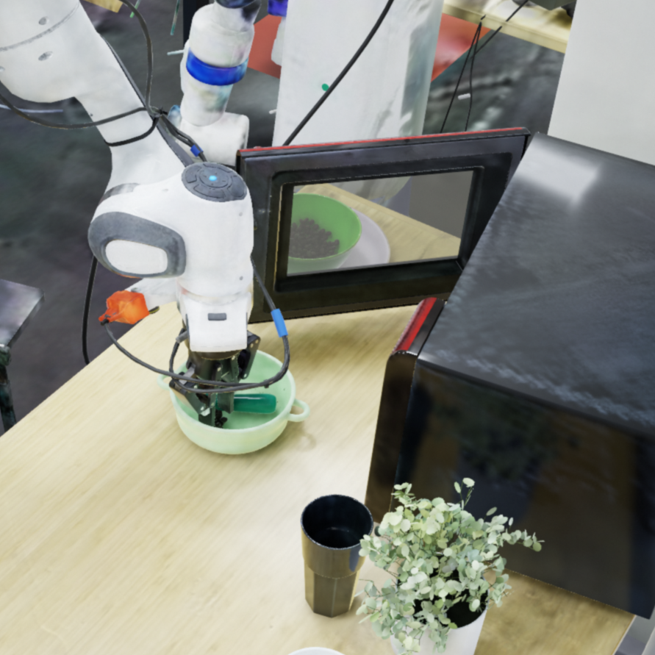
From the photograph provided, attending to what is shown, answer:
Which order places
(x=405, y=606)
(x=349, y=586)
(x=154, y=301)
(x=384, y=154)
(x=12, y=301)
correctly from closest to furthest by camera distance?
(x=405, y=606) < (x=349, y=586) < (x=154, y=301) < (x=384, y=154) < (x=12, y=301)

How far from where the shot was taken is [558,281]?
148.6cm

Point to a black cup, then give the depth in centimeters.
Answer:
(337, 556), 138.8 centimeters

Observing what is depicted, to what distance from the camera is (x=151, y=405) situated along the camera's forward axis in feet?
5.62

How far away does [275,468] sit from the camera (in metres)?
1.64

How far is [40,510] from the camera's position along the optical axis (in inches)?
61.73

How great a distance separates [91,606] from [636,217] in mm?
775

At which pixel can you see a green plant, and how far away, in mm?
[442, 595], 1307 mm

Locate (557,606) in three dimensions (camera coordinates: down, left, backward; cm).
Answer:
(31.5, -26.0, -150.4)

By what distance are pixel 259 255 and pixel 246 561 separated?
0.41m

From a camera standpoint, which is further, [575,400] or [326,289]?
[326,289]

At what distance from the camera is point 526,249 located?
1.53 m

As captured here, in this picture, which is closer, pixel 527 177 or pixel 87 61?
pixel 87 61

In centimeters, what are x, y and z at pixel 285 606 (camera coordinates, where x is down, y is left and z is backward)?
(30.9, 4.7, -148.3)

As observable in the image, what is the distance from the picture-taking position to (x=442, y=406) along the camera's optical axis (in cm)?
139.4

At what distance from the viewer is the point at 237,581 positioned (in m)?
1.50

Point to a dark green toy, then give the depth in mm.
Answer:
(242,403), 1690 mm

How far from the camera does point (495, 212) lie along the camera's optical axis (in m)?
1.57

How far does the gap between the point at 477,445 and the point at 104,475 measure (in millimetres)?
477

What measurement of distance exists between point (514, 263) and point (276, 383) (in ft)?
1.23
